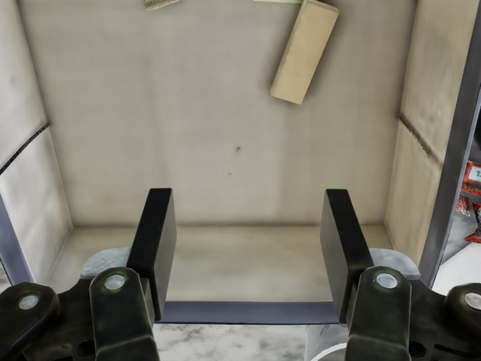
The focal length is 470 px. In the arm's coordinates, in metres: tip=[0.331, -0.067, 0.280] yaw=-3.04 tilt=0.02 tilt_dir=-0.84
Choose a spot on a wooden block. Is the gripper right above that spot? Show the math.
Wooden block: pixel (293, 78)
Spot straight below the gripper: (246, 26)
Gap right in the image ≈ 0.037 m
Gap up in the image ≈ -0.036 m
Image right, in the arm's axes = (cos(yaw), sin(yaw)) = (cos(-3.04), sin(-3.04)) = (-0.995, -0.101)
Image up, in the arm's axes = (-sin(yaw), cos(yaw)) = (0.101, -0.995)
Move = gap right · image right + gap up · image up = 0.037 · (-0.995, -0.101) + (-0.036) · (0.101, -0.995) = (-0.040, 0.032) m
Goal = tip + move = (0.331, -0.067) + (-0.040, 0.032) = (0.291, -0.035) m
Distance to move = √((-0.040)² + 0.032²) = 0.051 m
Lined up (within 0.02 m)? 0.051 ≥ 0.02, so no
